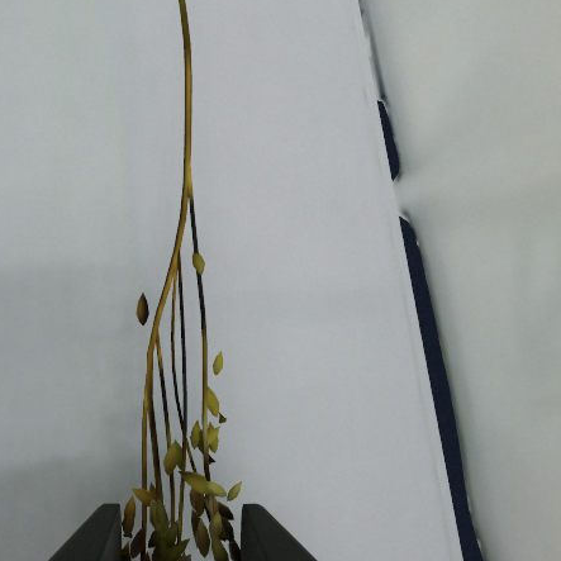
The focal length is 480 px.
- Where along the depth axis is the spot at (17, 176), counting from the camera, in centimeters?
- approximately 12.3cm
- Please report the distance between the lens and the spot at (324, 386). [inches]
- approximately 6.3in
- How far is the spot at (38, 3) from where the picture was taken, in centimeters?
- approximately 13.5cm
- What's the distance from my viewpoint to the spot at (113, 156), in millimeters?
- approximately 138mm
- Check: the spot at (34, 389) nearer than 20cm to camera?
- yes
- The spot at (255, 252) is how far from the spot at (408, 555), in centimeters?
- approximately 10.4cm
